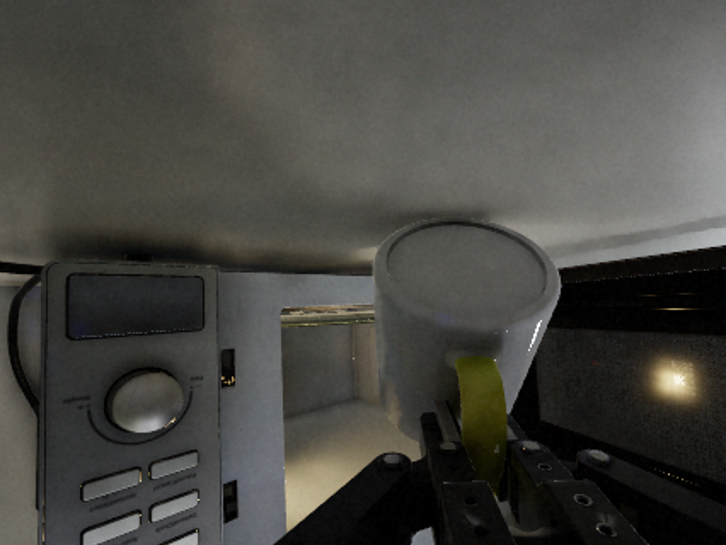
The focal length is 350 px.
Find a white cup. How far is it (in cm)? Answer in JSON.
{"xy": [457, 307], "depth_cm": 13.5}
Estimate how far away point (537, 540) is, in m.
0.076
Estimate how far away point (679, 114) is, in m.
0.090
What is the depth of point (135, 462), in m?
0.180
